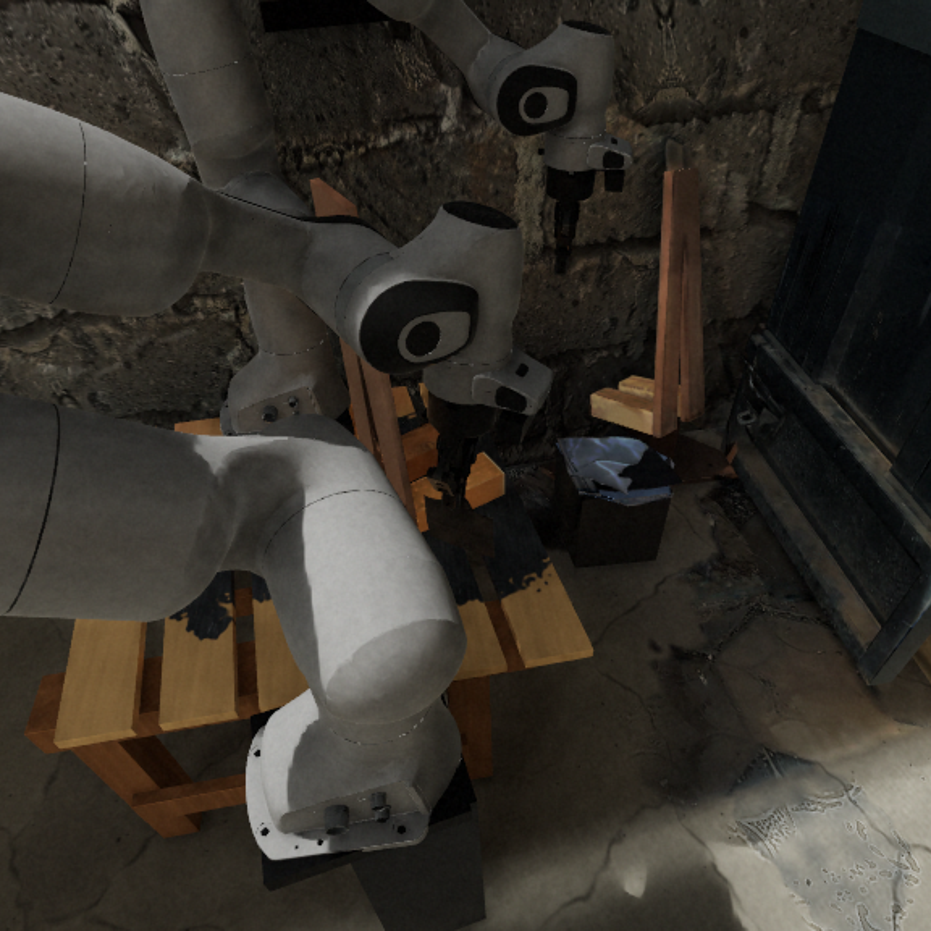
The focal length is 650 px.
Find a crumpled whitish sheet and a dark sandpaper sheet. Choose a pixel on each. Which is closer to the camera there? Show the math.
Crumpled whitish sheet: at (610, 450), depth ≈ 133.9 cm
Dark sandpaper sheet: at (450, 522), depth ≈ 81.5 cm
Depths: 81.5 < 133.9
Answer: dark sandpaper sheet
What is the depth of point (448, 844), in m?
0.729
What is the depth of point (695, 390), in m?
1.345
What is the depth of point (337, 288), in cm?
55.4
